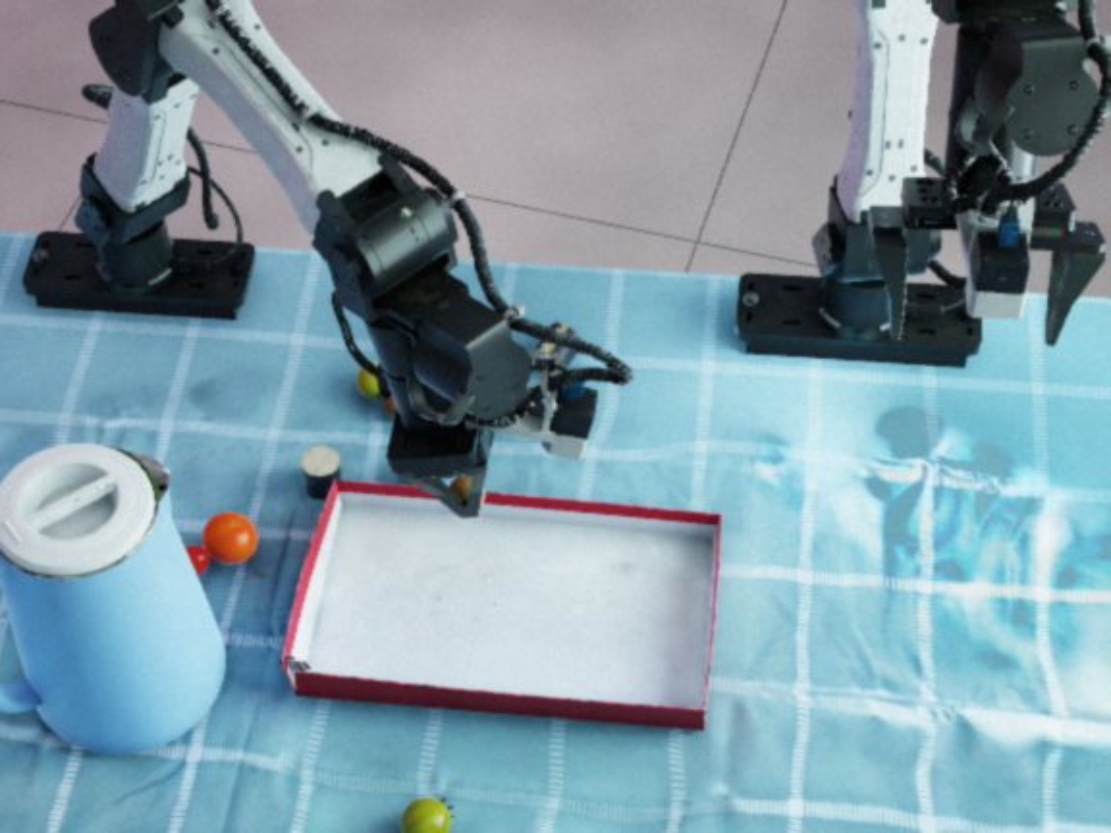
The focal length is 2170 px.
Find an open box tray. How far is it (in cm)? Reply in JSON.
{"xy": [473, 635], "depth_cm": 166.8}
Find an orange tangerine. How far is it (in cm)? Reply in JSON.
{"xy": [242, 537], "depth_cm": 170.5}
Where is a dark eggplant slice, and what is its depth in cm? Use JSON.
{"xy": [315, 475], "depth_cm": 174.1}
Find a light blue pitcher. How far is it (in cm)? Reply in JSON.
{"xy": [151, 637], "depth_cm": 153.6}
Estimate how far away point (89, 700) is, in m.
1.569
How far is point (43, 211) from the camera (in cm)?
286.5
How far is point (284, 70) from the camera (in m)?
1.479
